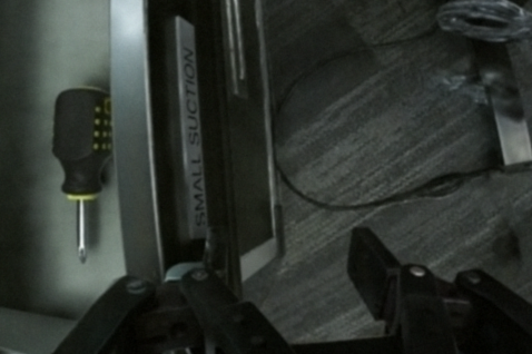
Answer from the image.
> wrist cam: the spot at pixel (37, 120) above or below the jaws' center line, how far
Give it in millimeters.
up: 45 millimeters
> The spot at pixel (37, 120) sideways from the fingers: how far (millimeters)?
left: 152 millimeters
> Compute the lateral displacement of the spot at pixel (6, 97) from the center of the fingertips. Give it in millimeters.
left: 186 millimeters
